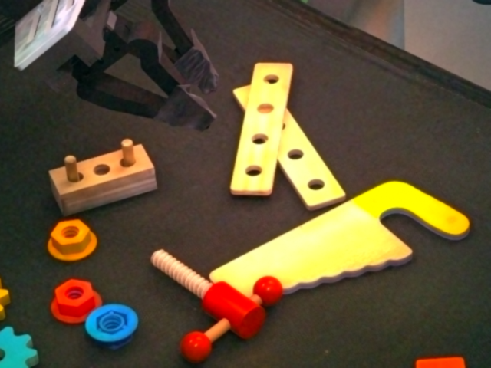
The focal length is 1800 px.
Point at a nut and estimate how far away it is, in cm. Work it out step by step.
Pixel: (64, 244)
Opposite edges: (56, 258), (85, 225)
Size in the image = √((85 − 56)² + (258 − 225)²) = 44 px
Physical size ≈ 3.1 cm
Depth = focal length × physical size ÷ size in the image = 1800 × 3.1 ÷ 44 = 126.8 cm
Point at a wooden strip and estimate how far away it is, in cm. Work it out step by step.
Pixel: (268, 157)
Opposite edges: (242, 125), (281, 132)
Size in the image = √((281 − 242)² + (132 − 125)²) = 40 px
Physical size ≈ 3.0 cm
Depth = focal length × physical size ÷ size in the image = 1800 × 3.0 ÷ 40 = 135.0 cm
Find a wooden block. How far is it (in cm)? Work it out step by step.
Pixel: (67, 187)
Opposite edges: (52, 190), (151, 161)
Size in the image = √((151 − 52)² + (190 − 161)²) = 103 px
Physical size ≈ 7.3 cm
Depth = focal length × physical size ÷ size in the image = 1800 × 7.3 ÷ 103 = 127.6 cm
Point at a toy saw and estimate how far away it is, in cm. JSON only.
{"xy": [308, 252], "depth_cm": 122.2}
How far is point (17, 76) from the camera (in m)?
1.418
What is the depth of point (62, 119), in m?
1.371
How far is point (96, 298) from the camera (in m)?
1.211
